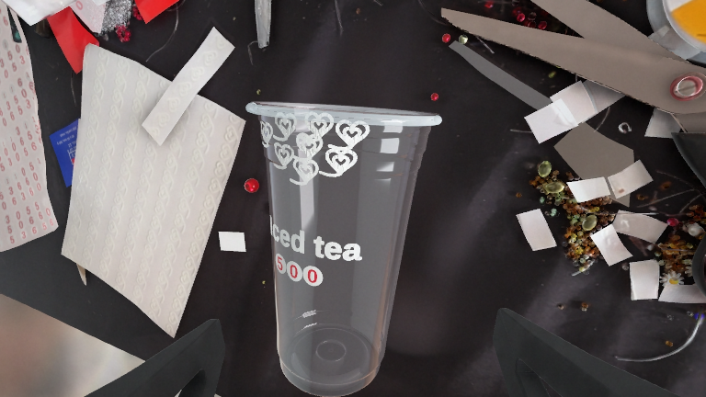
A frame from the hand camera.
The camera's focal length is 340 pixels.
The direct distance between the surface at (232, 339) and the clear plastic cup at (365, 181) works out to 205 mm.
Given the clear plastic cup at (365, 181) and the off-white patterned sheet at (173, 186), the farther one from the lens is the off-white patterned sheet.
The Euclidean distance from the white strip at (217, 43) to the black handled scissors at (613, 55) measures 224 mm.
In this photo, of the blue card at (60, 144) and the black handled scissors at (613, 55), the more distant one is the blue card.
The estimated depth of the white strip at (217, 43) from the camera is 227 mm.
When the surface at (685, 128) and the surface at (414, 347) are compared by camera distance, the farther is the surface at (414, 347).
